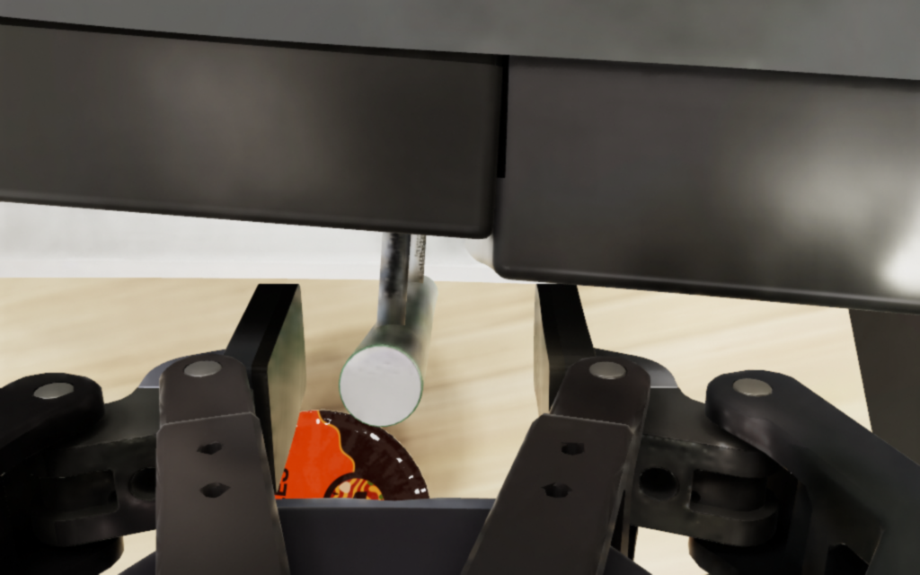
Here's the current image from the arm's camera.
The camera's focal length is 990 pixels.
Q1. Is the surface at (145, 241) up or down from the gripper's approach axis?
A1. down

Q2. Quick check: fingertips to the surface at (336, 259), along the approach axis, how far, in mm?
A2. 192 millimetres

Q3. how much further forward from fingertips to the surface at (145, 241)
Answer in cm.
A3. 19.4 centimetres

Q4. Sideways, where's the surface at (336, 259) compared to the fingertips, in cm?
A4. 4.0 centimetres left

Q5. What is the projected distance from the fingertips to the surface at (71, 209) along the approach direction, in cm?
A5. 19.9 centimetres

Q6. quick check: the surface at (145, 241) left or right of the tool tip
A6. left

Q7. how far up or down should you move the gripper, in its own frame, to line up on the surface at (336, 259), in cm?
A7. 5.1 centimetres down

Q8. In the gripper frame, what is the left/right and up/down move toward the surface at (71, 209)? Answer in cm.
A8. 14.3 centimetres left, then 3.3 centimetres down

